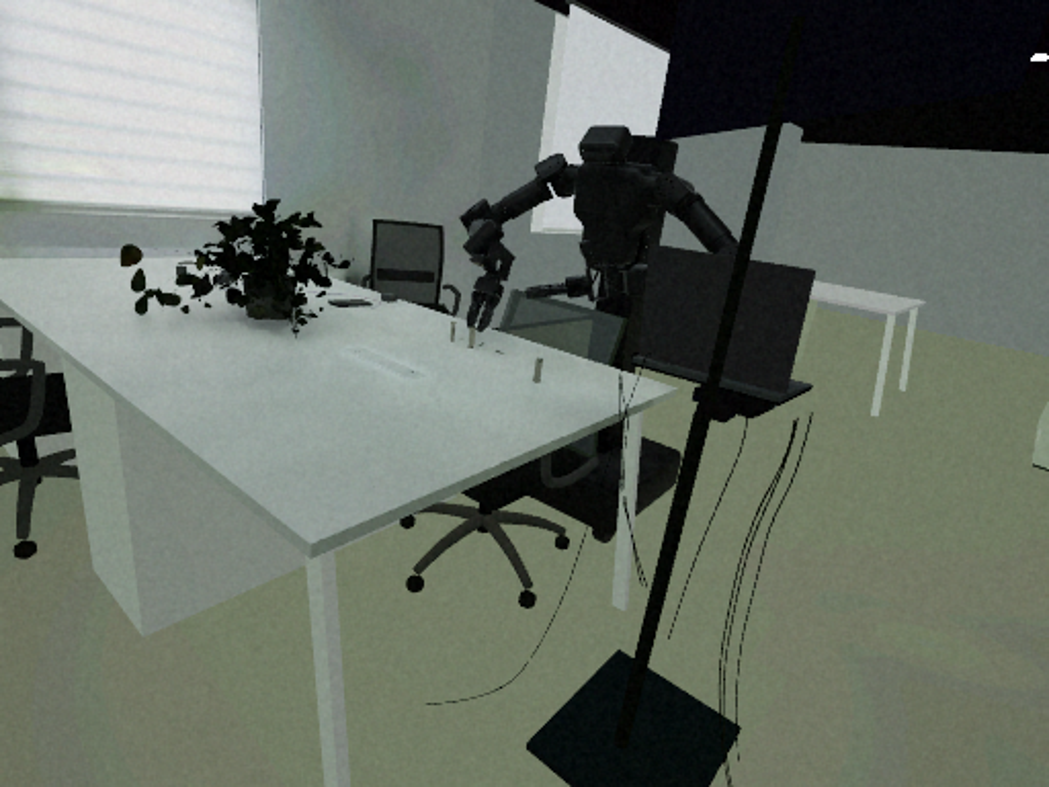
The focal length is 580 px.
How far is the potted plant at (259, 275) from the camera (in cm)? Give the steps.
Actual size ≈ 30.3 cm
Endpoints: (247, 315), (277, 223)
Size in pixels = √((277 - 247)² + (315 - 223)²) = 97 px
Depth = focal length · actual size / size in pixels = 580 · 30.3 / 97 = 181.2 cm
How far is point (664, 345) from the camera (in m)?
1.220
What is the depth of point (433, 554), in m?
1.818
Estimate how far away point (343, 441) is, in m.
1.101
